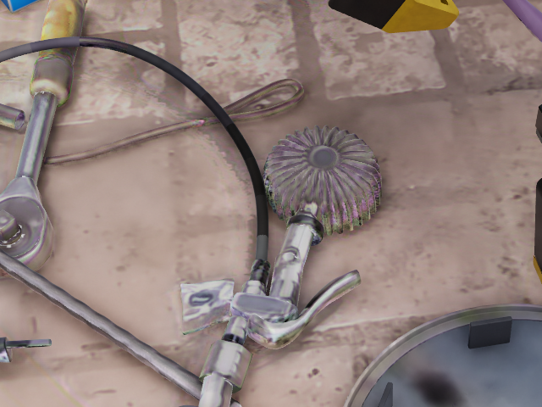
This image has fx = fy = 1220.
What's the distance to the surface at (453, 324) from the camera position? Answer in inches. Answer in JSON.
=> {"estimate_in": 27.9}
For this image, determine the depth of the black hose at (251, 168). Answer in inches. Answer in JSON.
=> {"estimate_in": 32.0}
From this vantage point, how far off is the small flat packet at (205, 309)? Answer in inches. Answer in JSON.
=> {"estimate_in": 29.3}
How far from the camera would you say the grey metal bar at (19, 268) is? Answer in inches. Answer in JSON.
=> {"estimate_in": 29.3}
